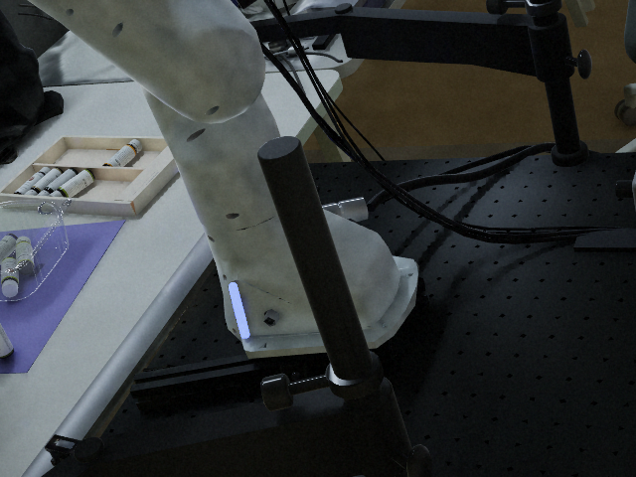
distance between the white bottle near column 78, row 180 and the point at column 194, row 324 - 0.52 m
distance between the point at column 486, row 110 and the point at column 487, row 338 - 2.02 m
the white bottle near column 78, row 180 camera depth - 1.77 m
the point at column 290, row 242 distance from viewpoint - 0.76 m
